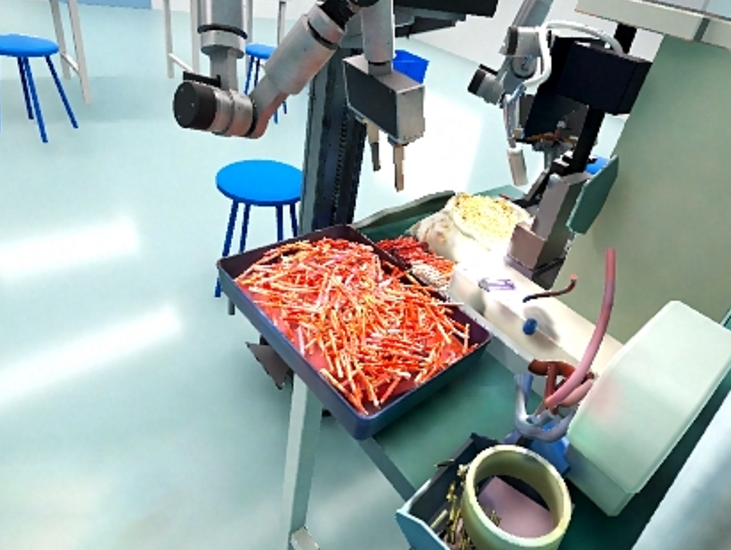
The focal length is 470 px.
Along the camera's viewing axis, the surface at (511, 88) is 1.0 metres out.
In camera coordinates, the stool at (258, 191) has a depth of 1.5 metres.
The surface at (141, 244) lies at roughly 2.0 metres from the camera.
